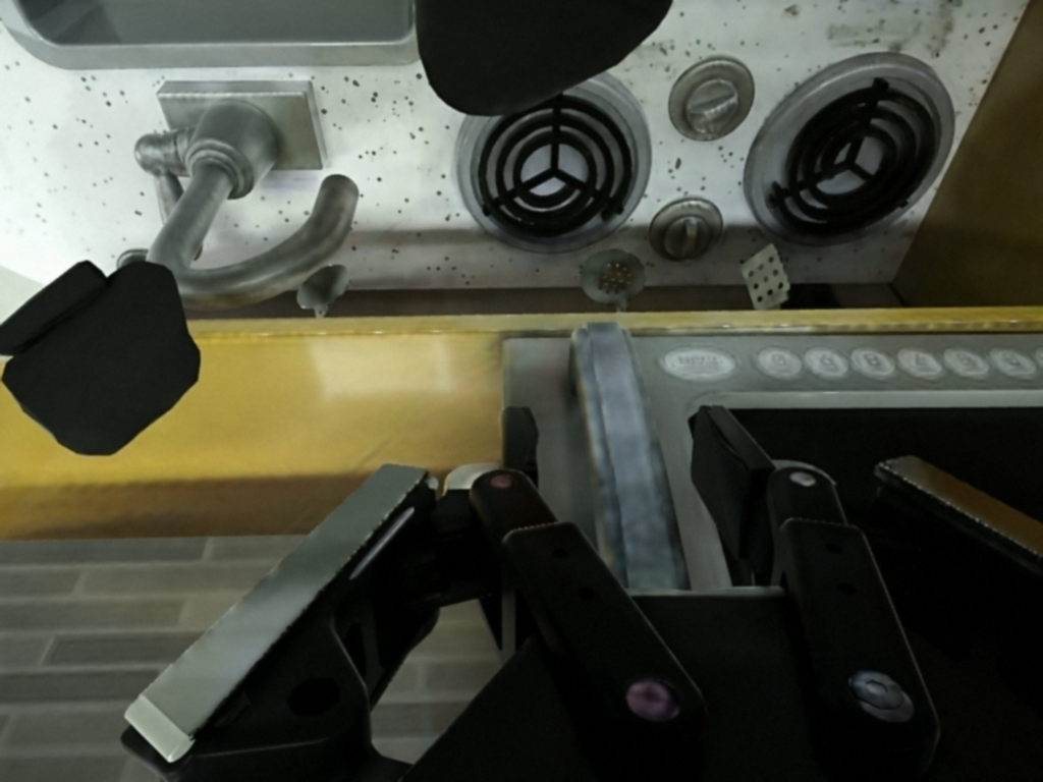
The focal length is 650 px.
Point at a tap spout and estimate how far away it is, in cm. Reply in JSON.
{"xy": [173, 255], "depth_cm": 30.7}
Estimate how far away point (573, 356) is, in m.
0.202
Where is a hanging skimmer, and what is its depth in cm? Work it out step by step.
Location: (639, 281)
Edge pixels: (584, 263), (641, 291)
Size in pixels = sqrt((641 - 584)^2 + (291 - 263)^2) = 64 px
True size: about 4.3 cm
Depth = focal length * true size / size in pixels = 650 * 4.3 / 64 = 43.7 cm
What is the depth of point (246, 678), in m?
0.076
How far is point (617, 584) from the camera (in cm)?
8.9
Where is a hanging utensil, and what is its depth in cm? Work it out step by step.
Location: (762, 288)
Edge pixels: (747, 287), (785, 273)
Size in pixels = sqrt((785 - 747)^2 + (287 - 273)^2) = 40 px
True size: about 2.7 cm
Depth = focal length * true size / size in pixels = 650 * 2.7 / 40 = 43.9 cm
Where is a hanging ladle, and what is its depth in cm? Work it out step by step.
Location: (314, 298)
Edge pixels: (305, 309), (342, 265)
Size in pixels = sqrt((342 - 305)^2 + (309 - 265)^2) = 57 px
True size: about 3.8 cm
Depth = focal length * true size / size in pixels = 650 * 3.8 / 57 = 43.3 cm
